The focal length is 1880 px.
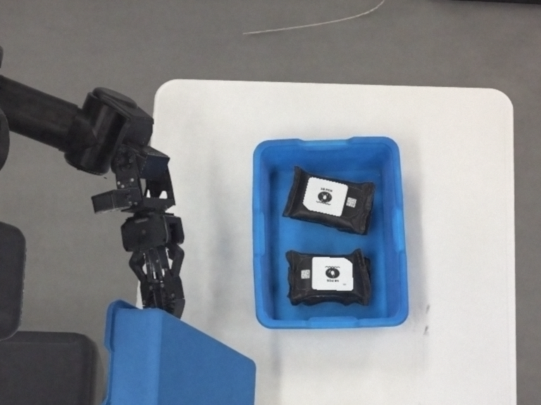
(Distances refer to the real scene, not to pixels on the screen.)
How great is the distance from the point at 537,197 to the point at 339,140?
95.2 centimetres

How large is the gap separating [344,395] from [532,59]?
1.27 m

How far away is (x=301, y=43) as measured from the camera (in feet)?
13.18

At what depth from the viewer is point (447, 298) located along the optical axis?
3026mm

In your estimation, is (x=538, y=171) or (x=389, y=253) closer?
(x=389, y=253)

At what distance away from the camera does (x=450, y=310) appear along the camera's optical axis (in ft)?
9.90

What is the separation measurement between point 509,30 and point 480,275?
1113mm

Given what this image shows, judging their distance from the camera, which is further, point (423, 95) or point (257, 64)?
point (257, 64)

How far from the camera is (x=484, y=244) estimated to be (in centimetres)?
305.8

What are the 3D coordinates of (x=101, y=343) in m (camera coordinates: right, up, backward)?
(-0.341, -0.284, -3.787)

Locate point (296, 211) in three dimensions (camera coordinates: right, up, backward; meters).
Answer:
(0.041, -0.015, -3.017)

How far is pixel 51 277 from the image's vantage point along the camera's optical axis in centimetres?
383.7

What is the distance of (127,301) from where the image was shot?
150.30 inches

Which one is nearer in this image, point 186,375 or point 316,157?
point 186,375

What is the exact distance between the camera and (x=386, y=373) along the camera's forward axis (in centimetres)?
298.2

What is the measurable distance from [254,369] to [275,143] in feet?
1.27

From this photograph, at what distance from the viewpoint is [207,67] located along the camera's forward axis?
4.00 meters

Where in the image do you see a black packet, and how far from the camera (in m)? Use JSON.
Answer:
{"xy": [311, 280], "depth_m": 2.965}
